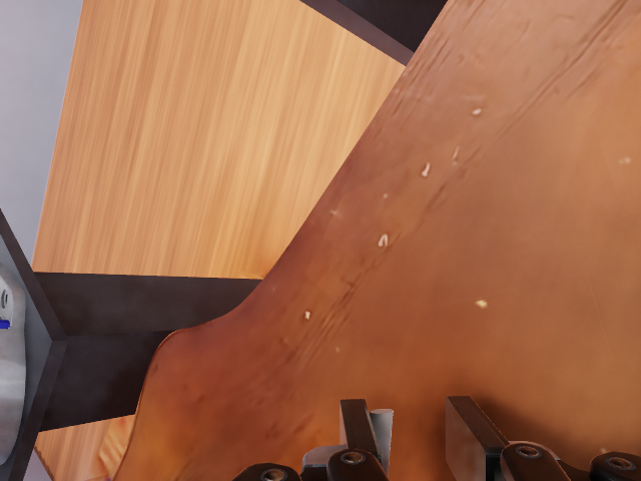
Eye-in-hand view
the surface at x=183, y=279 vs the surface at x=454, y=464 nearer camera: the surface at x=454, y=464
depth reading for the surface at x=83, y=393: 49.7 cm
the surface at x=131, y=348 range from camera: 50.8 cm
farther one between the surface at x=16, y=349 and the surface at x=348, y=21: the surface at x=348, y=21
